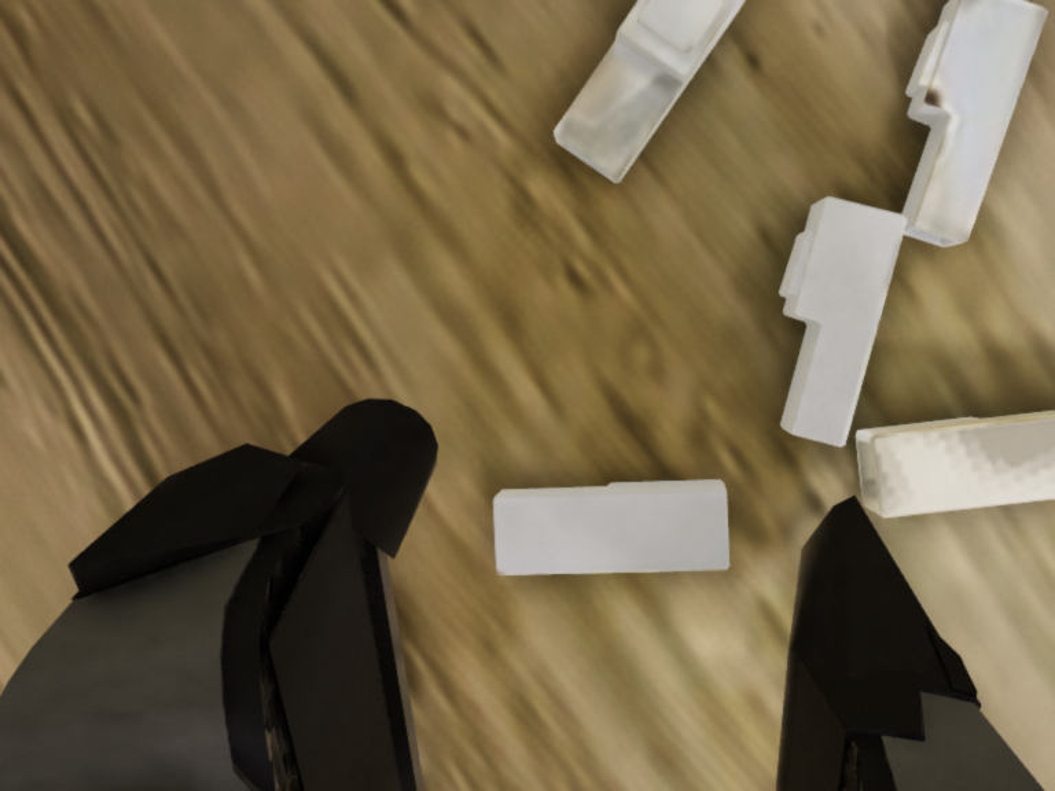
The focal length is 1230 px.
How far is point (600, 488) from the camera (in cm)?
13.9
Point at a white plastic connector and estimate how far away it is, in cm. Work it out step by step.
Location: (539, 547)
Edges: (494, 531), (727, 524)
Span in the image = sqrt((727 - 494)^2 + (531 - 524)^2) = 233 px
Actual span: about 2.6 cm
Distance from the camera = focal length * actual span / span in the image = 1230 * 2.6 / 233 = 13.7 cm
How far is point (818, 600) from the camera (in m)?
0.111
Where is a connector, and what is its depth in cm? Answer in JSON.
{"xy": [927, 455], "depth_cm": 13.2}
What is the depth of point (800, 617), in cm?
11.1
